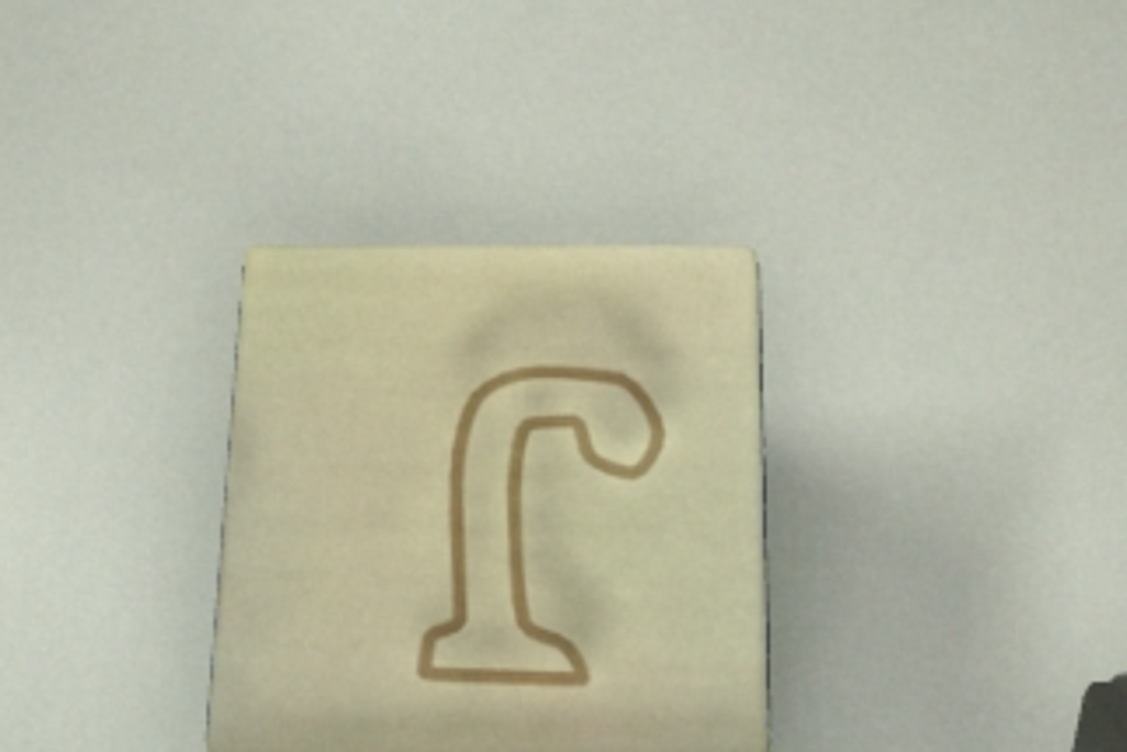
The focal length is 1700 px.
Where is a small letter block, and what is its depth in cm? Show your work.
Location: (442, 470)
Edge pixels: (220, 538), (765, 538)
Size in pixels = 765 - 220 = 545 px
Physical size ~ 2.9 cm
Distance from the camera = focal length * physical size / size in pixels = 1700 * 2.9 / 545 = 9.0 cm
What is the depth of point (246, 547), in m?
0.089
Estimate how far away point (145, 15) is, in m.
0.133
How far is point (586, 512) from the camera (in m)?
0.090
